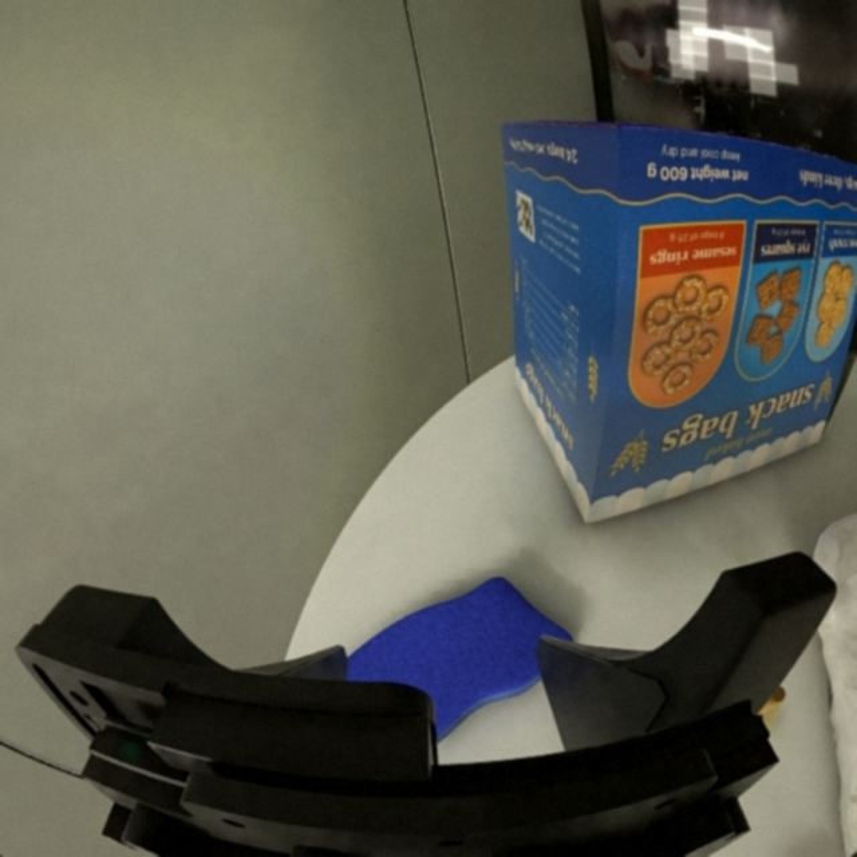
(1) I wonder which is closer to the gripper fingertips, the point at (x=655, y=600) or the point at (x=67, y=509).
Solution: The point at (x=655, y=600)
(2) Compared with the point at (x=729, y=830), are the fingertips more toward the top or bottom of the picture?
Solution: Top
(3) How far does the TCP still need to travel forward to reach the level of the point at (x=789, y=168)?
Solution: 5.6 cm
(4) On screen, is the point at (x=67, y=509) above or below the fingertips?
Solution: Above
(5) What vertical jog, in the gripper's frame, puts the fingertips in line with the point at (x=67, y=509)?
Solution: 5.0 cm down
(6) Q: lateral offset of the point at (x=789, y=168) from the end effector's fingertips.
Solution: 17.0 cm right
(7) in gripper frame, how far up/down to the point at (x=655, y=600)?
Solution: 3.6 cm down
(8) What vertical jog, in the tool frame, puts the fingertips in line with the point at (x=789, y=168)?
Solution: 20.4 cm up
